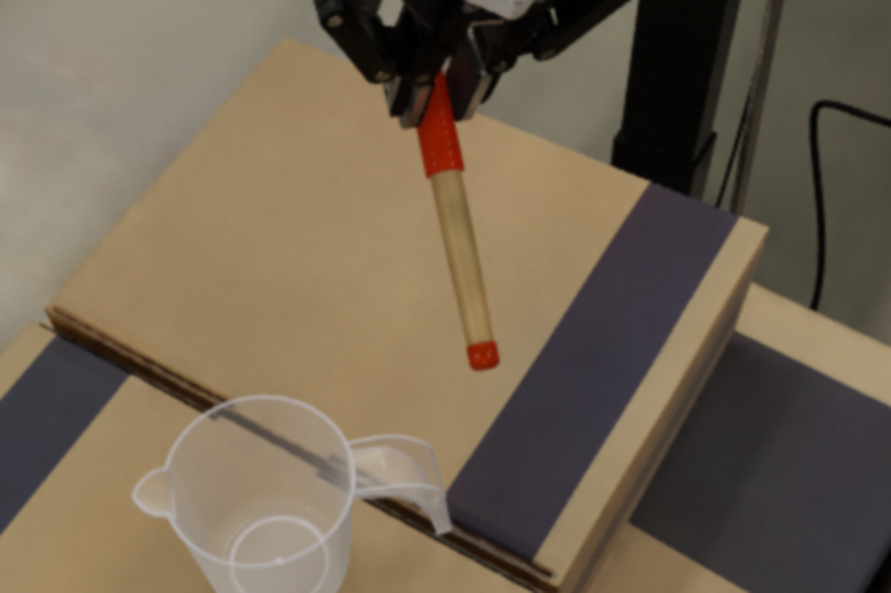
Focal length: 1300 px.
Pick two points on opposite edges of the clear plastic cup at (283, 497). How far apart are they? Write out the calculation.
Real size ≈ 9.8 cm
Endpoints: (191, 552), (388, 435)
Apparent size = √((388 − 191)² + (552 − 435)²) = 229 px
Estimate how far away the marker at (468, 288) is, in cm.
53.8
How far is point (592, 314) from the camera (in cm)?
68.6
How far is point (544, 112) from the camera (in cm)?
169.4
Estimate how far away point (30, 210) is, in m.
1.72
